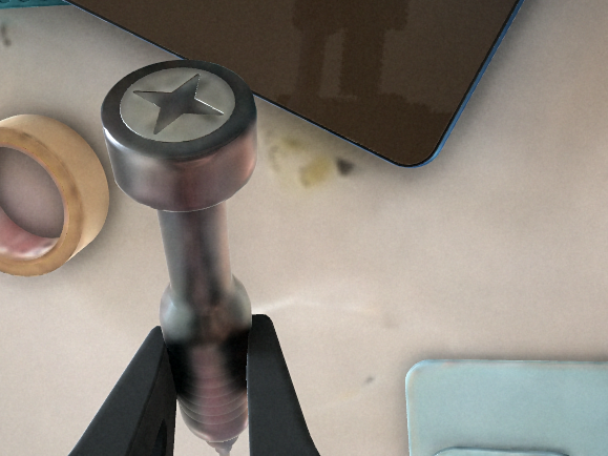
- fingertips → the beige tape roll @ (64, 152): 0.096 meters.
